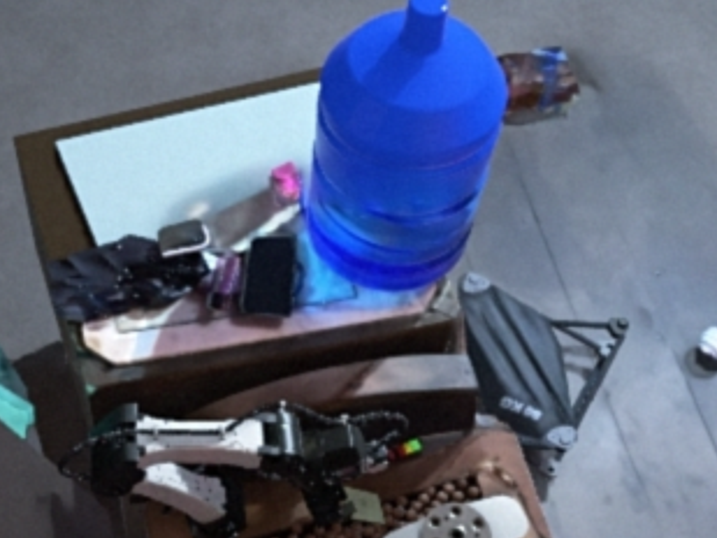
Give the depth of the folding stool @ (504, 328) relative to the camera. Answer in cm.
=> 267 centimeters
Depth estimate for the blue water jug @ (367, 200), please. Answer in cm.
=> 181 centimeters
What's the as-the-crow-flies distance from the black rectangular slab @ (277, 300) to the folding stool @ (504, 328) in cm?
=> 85 centimeters
